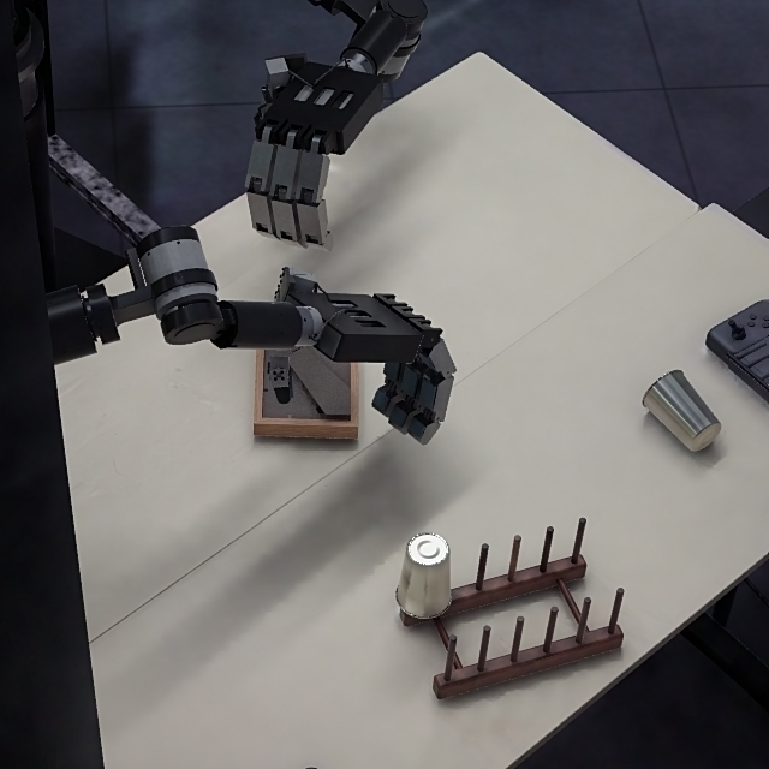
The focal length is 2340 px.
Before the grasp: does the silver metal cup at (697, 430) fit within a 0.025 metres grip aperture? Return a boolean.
False

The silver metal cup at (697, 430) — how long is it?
0.10 metres.

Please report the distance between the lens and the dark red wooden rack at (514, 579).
2.55 metres.

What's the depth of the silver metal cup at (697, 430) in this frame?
2.69 metres.

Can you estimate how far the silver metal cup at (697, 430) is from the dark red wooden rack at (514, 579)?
0.30 metres.

